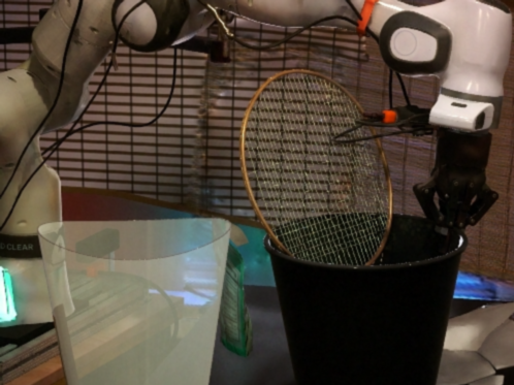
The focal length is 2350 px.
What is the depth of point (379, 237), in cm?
333.5
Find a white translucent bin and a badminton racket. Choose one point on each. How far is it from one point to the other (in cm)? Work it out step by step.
White translucent bin: pixel (108, 317), depth ≈ 297.8 cm
Badminton racket: pixel (315, 73), depth ≈ 327.8 cm
Offset in the image plane ≈ 41.6 cm
Depth offset = 327.8 - 297.8 = 30.0 cm
Total distance = √(offset in the image plane² + depth offset²) = √(41.6² + 30.0²) = 51.3 cm
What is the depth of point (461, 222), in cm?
325.4
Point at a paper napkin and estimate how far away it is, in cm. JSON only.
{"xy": [466, 338], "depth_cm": 351.3}
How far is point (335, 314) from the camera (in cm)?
311.4
